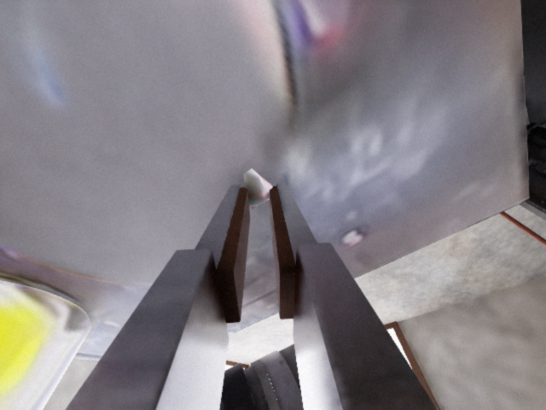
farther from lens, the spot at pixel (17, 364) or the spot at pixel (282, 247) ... The spot at pixel (17, 364).
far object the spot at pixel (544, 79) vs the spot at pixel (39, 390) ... The spot at pixel (544, 79).
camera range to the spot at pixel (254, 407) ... 13 cm.
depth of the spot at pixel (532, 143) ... 45 cm.
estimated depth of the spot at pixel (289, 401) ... 13 cm.
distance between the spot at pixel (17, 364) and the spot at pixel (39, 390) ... 3 cm.
